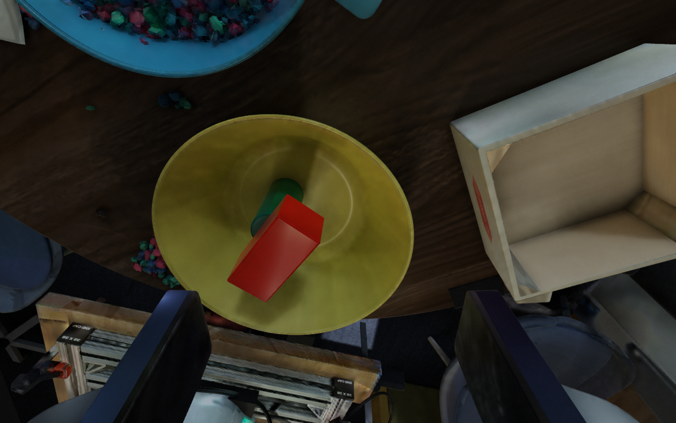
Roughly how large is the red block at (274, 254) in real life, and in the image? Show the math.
Actual span: about 6.6 cm
Edges: (246, 292), (310, 208)
Apparent span = sqrt((310 - 246)^2 + (292 - 208)^2) = 106 px
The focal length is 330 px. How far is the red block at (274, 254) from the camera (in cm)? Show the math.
Distance from the camera = focal length * actual span / apparent span = 330 * 6.6 / 106 = 20.5 cm
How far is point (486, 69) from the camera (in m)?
0.226
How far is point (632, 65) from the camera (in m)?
0.196
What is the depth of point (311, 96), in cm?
23.9
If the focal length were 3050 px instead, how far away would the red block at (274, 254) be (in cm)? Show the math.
Distance from the camera = focal length * actual span / apparent span = 3050 * 6.6 / 106 = 189.9 cm
